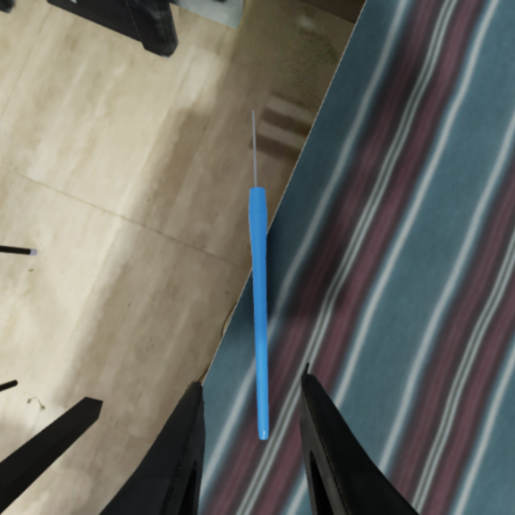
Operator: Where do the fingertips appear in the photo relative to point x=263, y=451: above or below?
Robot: Above.
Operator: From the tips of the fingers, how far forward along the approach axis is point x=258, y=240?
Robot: About 6.4 cm.
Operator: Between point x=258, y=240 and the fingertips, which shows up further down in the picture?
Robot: The fingertips.
